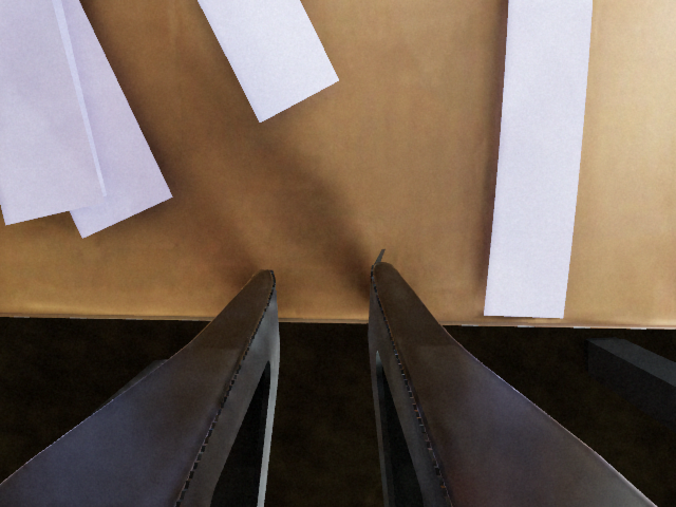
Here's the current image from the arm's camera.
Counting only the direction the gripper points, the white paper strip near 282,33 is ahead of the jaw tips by 30 mm.
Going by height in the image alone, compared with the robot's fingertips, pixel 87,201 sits higher.
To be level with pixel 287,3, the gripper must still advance 34 mm.
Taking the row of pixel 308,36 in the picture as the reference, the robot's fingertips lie below it.
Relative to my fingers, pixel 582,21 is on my right.
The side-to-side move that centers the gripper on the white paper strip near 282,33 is 8 mm left.
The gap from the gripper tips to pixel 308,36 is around 52 mm.
